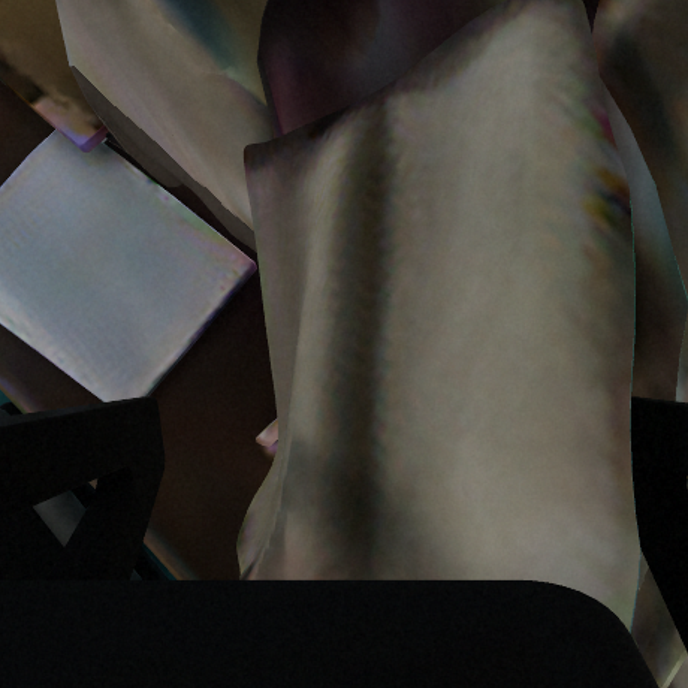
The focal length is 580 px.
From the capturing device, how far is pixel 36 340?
0.896 feet

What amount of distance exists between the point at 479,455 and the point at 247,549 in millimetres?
74

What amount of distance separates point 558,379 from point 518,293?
0.013m

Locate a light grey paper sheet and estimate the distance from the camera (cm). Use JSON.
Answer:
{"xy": [88, 246], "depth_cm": 28.4}

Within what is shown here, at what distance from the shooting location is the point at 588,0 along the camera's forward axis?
4.00 inches

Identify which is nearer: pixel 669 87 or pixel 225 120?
pixel 669 87

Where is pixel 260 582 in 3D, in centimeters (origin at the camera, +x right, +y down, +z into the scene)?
(-0.3, 1.0, 2.4)

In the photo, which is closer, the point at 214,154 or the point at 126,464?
the point at 126,464

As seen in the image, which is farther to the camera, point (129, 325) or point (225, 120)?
point (129, 325)

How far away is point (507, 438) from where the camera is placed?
0.082 metres

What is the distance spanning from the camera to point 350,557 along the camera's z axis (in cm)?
9.4

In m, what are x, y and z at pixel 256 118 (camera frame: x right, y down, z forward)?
(-0.029, -0.074, 0.192)

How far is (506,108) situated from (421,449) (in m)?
0.055

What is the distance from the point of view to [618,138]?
0.367 feet

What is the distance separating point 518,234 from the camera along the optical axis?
3.29 inches

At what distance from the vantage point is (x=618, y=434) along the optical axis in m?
0.079

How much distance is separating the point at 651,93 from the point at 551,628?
4.03 inches

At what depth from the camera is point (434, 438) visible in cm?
8.8
